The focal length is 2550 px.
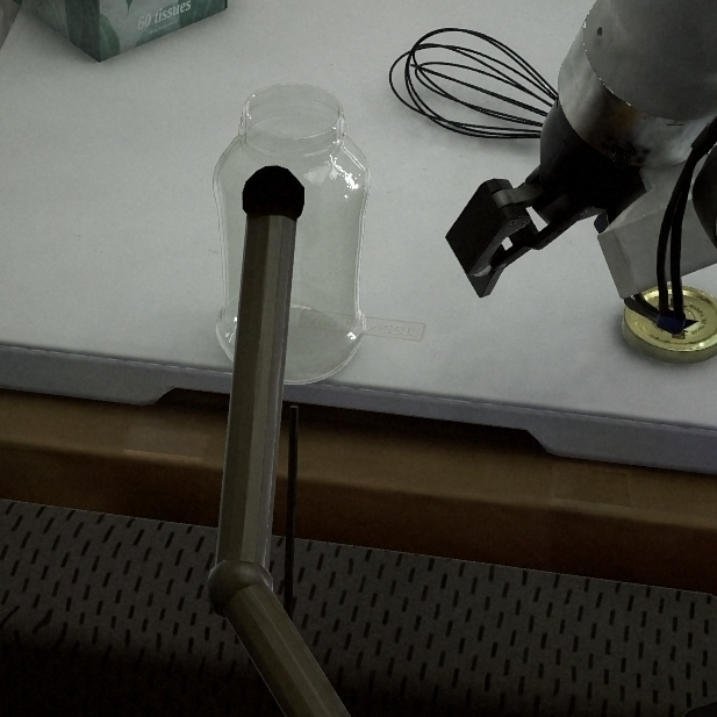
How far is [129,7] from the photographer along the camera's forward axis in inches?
69.64

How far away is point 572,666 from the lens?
141.8 centimetres

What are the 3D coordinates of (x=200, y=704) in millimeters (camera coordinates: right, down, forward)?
(-89, 196, 1441)

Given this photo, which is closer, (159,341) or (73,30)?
(159,341)

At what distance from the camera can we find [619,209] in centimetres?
139.1

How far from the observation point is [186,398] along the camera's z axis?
5.138ft

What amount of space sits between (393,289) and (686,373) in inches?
7.52

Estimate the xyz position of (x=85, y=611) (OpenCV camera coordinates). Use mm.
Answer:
(-154, 143, 1440)

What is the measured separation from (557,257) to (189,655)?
0.373m

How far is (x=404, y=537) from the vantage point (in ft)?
5.032

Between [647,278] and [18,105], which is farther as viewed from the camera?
[18,105]

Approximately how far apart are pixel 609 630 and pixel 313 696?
1.869 ft

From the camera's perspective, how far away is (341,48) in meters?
1.800

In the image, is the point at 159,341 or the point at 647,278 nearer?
the point at 647,278

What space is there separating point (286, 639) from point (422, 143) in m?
0.838

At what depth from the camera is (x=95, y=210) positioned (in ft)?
5.391

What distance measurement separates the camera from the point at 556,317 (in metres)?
1.568
